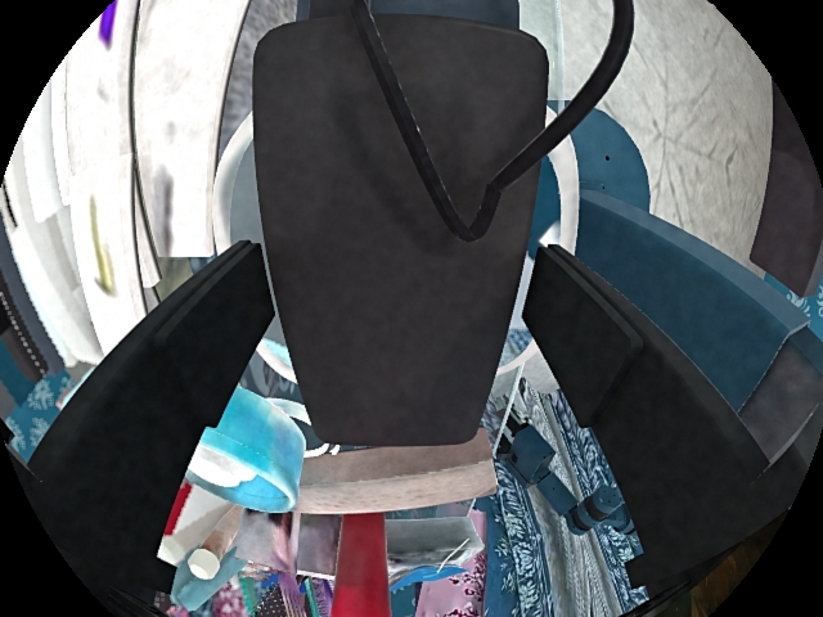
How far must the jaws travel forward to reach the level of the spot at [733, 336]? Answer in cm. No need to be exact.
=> Approximately 5cm
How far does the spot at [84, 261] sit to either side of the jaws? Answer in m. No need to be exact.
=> 0.15m to the left
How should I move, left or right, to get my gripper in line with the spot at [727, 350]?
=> Right
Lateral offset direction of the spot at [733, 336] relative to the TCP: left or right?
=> Right
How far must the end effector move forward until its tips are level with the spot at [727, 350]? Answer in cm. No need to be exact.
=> Approximately 5cm
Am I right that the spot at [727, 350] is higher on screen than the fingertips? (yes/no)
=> No
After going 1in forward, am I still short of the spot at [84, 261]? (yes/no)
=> No
